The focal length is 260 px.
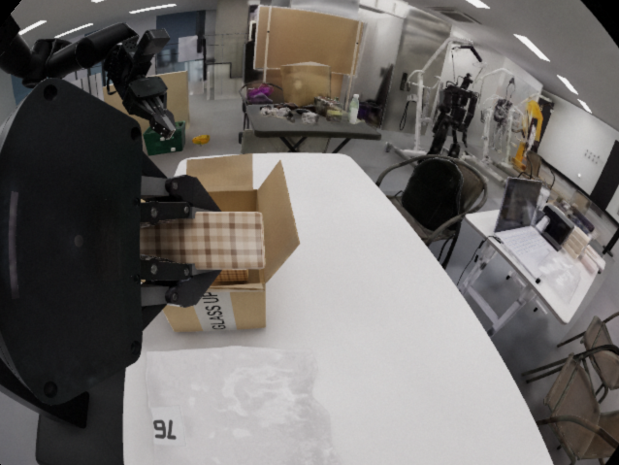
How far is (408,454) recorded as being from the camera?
0.226 metres

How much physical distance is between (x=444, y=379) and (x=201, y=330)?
1.223 ft

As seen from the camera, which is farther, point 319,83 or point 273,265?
point 319,83

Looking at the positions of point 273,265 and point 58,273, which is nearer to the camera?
point 58,273

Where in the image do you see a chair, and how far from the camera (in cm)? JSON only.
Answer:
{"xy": [572, 379], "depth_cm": 56.3}

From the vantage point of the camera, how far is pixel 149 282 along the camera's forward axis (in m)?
0.117

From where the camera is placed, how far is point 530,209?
0.888 metres

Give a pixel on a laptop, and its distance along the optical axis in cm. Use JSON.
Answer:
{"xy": [524, 207], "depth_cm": 85.9}

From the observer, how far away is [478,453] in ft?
0.699

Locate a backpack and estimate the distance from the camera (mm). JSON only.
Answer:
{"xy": [432, 182], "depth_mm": 1222}

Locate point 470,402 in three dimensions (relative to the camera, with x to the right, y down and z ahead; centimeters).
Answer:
(24.3, 25.2, 28.0)

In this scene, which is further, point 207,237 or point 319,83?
point 319,83

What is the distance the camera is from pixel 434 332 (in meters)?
0.382

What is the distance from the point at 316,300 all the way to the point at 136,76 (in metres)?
0.551

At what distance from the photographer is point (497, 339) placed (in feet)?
4.010

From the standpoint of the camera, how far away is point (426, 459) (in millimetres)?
218

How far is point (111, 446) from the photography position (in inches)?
18.31

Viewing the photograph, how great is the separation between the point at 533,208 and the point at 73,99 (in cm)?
139.5

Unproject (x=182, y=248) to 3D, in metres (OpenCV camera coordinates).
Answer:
(-0.066, 0.008, 0.124)

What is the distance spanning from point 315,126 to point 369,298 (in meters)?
1.204
